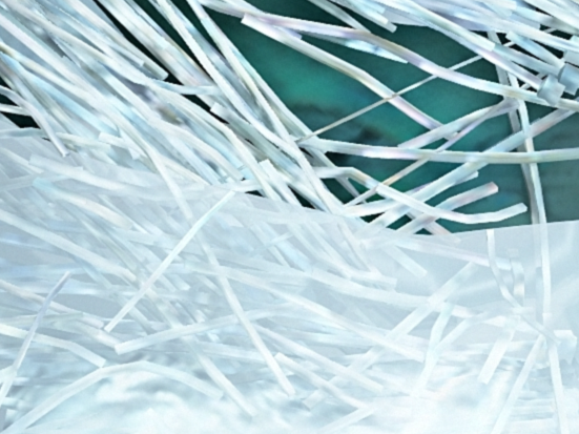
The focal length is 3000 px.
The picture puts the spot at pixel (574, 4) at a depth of 61.0 cm.
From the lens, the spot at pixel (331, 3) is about 60.6 cm away.
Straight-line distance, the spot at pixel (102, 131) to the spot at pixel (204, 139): 2.0 cm.
